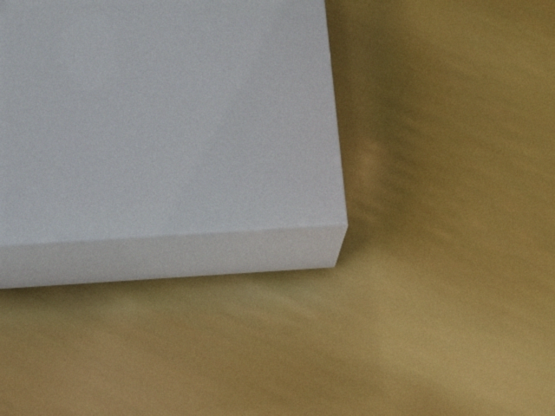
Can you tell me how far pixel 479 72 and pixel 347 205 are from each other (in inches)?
4.06

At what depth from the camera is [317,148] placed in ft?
2.104

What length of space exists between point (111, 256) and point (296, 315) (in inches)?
3.72

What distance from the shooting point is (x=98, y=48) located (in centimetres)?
65.3

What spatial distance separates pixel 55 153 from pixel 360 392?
0.178m

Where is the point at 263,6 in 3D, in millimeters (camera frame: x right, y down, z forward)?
(-7, -94, 667)

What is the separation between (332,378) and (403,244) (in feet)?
0.250

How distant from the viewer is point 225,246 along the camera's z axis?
2.100 ft

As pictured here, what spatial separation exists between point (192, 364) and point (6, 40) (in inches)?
6.75

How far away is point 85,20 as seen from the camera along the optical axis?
658mm

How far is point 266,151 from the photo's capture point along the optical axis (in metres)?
0.639

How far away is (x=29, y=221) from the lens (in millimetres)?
618

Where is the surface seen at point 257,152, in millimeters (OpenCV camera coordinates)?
(-9, -25, 638)

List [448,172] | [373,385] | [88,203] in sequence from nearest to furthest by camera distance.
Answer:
[88,203], [373,385], [448,172]

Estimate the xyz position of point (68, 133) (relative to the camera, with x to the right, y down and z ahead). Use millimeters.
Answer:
(-93, -33, 635)

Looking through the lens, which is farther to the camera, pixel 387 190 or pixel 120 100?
pixel 387 190

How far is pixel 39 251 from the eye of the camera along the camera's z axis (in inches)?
24.57

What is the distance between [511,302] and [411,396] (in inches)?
2.71

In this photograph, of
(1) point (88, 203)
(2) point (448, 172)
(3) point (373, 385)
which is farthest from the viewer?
(2) point (448, 172)

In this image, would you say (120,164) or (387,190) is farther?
(387,190)

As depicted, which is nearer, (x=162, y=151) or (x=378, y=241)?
(x=162, y=151)

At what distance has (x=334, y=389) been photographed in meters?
0.661

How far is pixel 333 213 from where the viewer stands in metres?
0.630
